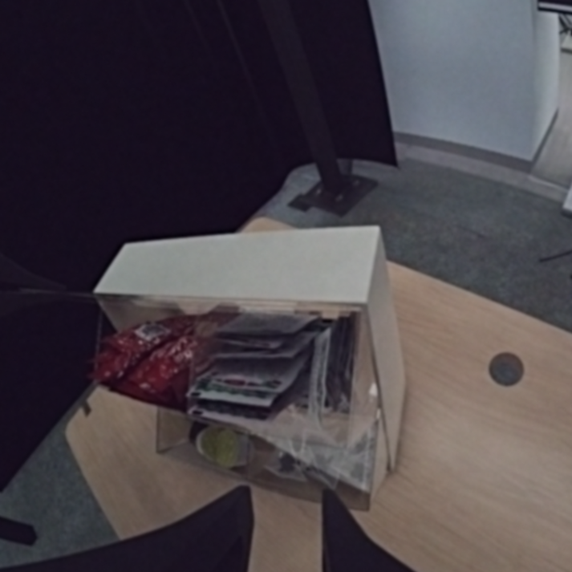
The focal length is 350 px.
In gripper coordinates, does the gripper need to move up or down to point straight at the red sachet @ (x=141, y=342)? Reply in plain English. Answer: For pointing at the red sachet @ (x=141, y=342), the required vertical shift in the gripper frame is down.
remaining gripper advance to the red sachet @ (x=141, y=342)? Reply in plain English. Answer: The fingertips would draw level with the red sachet @ (x=141, y=342) after a forward move of 205 millimetres.
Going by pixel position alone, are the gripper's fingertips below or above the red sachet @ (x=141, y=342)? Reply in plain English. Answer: In the picture, the gripper's fingertips are below the red sachet @ (x=141, y=342).
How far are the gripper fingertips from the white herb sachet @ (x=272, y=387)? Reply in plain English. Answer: Distance from the fingertips to the white herb sachet @ (x=272, y=387): 154 millimetres.
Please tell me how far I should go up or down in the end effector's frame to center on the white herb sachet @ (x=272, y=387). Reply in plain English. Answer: The up/down offset of the white herb sachet @ (x=272, y=387) from the tool axis, in the end effector's frame, is 24 millimetres down.
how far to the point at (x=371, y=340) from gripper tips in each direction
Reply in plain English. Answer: Measured from the fingertips in the gripper frame, the point at (x=371, y=340) lies 40 millimetres to the right, 12 millimetres up and 142 millimetres forward.
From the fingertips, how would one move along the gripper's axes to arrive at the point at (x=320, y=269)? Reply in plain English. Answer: The fingertips will meet the point at (x=320, y=269) after a gripper-frame move of 7 millimetres to the right, 57 millimetres up and 153 millimetres forward.
